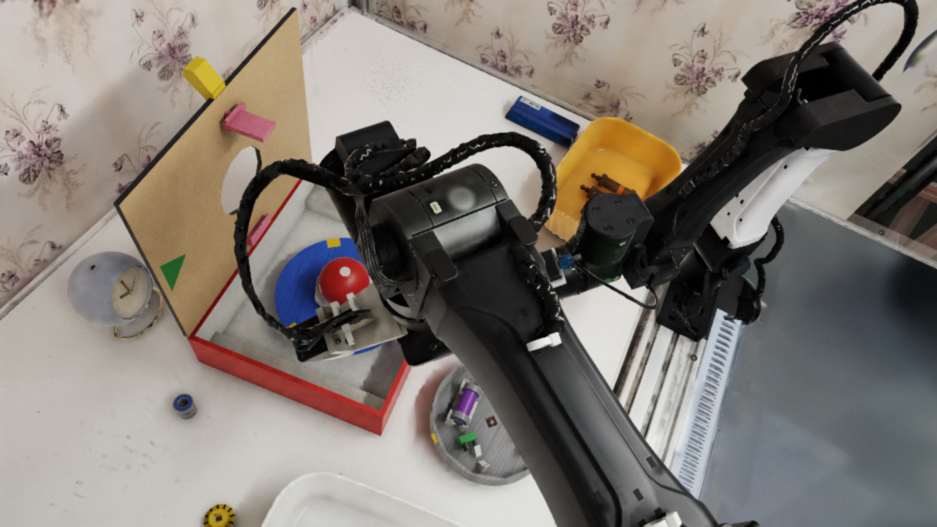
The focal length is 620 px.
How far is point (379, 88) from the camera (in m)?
1.08
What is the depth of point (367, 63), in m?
1.10
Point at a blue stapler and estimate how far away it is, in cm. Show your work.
Position in the image: (522, 107)
Edges: (511, 106), (575, 138)
Apparent size = √((575 - 511)² + (138 - 106)²) = 72 px
Real size ≈ 12.1 cm
Distance from the camera = focal length · real size / apparent size = 620 · 12.1 / 72 = 104.2 cm
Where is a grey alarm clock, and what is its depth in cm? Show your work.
Position in the image: (90, 286)
Edges: (74, 268), (159, 316)
Apparent size = √((159 - 74)² + (316 - 268)²) = 98 px
Real size ≈ 11.3 cm
Distance from the camera = focal length · real size / apparent size = 620 · 11.3 / 98 = 71.5 cm
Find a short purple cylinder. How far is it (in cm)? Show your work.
Position in the image: (468, 398)
Edges: (457, 423), (474, 384)
Apparent size = √((474 - 457)² + (423 - 384)²) = 43 px
Real size ≈ 5.1 cm
Distance from the camera = focal length · real size / apparent size = 620 · 5.1 / 43 = 73.5 cm
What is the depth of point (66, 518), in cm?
65.7
